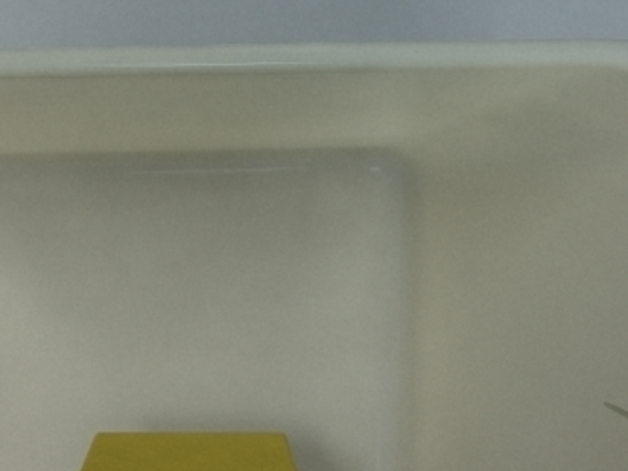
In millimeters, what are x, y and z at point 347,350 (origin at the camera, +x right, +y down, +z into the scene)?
(11, 43, 252)

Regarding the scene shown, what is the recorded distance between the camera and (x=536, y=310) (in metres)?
0.17

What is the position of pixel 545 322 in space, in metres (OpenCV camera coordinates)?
(0.053, 0.021, 0.168)

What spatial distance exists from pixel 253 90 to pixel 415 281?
0.14m

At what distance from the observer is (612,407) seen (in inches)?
5.71

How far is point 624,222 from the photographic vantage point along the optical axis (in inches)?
5.61

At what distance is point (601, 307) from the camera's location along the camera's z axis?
0.488 feet

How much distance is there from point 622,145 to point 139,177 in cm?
15.1

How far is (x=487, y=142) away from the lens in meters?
0.18

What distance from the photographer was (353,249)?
0.25 m

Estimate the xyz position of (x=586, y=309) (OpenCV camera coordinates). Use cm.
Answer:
(5.6, 1.6, 15.3)

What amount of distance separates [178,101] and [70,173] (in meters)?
0.12

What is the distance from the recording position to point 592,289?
152 mm

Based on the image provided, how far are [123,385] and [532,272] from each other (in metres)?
0.15

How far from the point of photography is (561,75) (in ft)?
0.40

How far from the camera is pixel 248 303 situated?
0.24 m

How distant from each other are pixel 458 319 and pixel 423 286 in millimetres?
28
